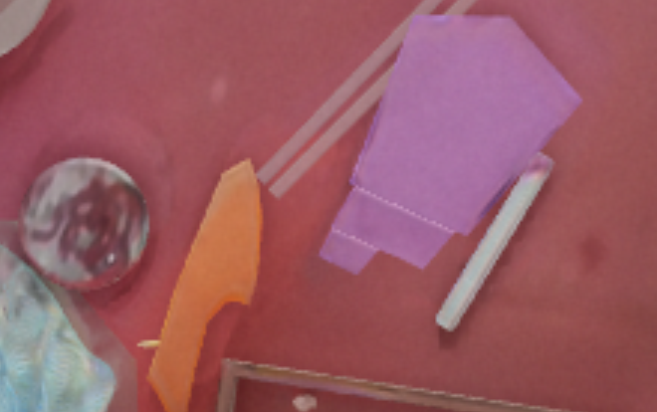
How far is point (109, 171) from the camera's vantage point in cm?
129.6

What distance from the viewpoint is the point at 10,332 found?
1.287m

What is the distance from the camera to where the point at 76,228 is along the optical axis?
4.243 ft

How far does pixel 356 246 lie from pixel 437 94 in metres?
0.091

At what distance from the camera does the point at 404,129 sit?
1300 mm

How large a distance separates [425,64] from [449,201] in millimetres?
74

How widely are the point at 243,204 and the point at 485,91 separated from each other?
14.2cm

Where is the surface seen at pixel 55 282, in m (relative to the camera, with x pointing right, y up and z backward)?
(-0.144, -0.040, -1.292)

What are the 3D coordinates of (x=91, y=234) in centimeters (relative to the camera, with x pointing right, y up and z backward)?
(-12.5, -1.5, -129.3)

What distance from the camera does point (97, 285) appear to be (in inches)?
50.82

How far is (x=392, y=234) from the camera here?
1300mm

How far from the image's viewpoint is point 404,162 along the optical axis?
1300mm

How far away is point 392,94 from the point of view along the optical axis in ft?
4.265

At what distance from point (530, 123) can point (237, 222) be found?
164mm
